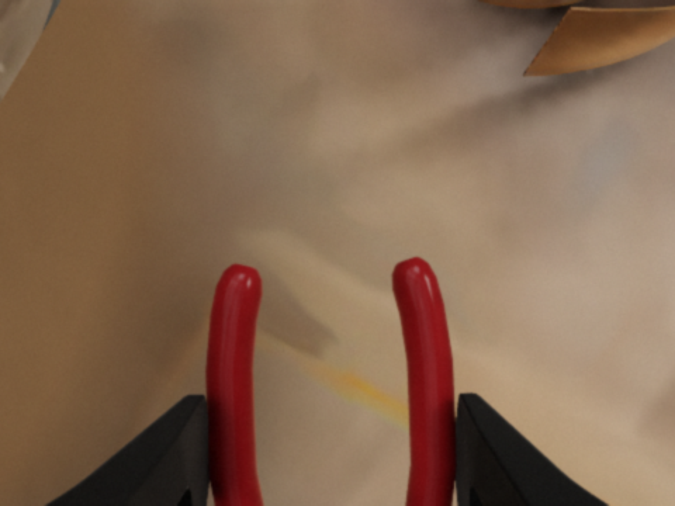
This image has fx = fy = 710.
Q1. What is the depth value of the red handled pliers @ [227, 363] (millimetres)? Format: JSON
A1. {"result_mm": 114}

Q2. Which of the spot at pixel [595, 47] and the spot at pixel [470, 505] is the camera farther from? Format: JSON
A2. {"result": "spot at pixel [595, 47]"}

Q3. The spot at pixel [421, 437] is how far from the camera (millimetres)? Format: JSON
A3. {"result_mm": 114}

Q4. Is the spot at pixel [577, 494] nearer than 130 mm to the camera or not? Format: JSON
A4. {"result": true}

Q5. Of the spot at pixel [612, 31] and the spot at pixel [236, 321], which one is farther from the camera? Format: JSON
A5. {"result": "spot at pixel [612, 31]"}

Q6. camera to the spot at pixel [234, 487] distance pls
(in millimetres) Format: JSON
A6. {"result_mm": 113}

